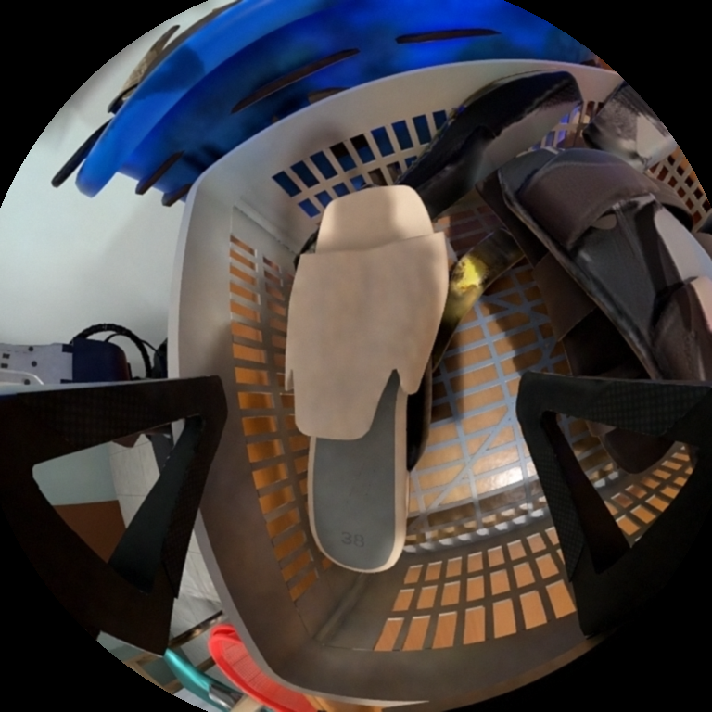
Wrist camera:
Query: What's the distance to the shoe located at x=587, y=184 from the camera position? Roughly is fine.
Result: 7 cm.
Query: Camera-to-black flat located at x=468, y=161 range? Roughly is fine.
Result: 13 cm.
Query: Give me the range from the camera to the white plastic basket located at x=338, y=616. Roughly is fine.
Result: 11 cm.
